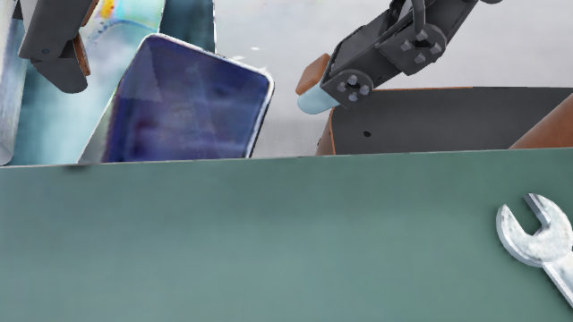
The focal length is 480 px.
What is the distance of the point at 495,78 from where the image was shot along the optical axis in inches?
47.04

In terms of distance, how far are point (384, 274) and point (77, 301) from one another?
0.078 meters

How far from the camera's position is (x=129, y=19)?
0.253 metres

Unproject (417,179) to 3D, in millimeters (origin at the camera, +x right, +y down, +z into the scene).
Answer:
(39, 5, 143)

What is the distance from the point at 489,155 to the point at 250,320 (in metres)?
0.088

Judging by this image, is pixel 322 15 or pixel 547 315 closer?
pixel 547 315

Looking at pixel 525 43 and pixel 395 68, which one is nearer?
pixel 395 68

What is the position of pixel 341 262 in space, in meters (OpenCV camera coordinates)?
(0.015, 0.027, 0.129)

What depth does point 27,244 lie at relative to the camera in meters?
0.122

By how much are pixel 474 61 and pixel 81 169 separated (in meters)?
1.228

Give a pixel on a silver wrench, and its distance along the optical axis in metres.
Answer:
(548, 239), 0.134 metres

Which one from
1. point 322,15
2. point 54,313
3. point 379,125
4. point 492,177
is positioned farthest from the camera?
point 322,15

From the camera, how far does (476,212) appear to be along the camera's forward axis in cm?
14.0

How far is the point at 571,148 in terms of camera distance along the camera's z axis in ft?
0.506

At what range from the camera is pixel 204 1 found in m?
0.268

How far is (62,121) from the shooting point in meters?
0.223

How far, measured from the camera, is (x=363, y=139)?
0.764 m
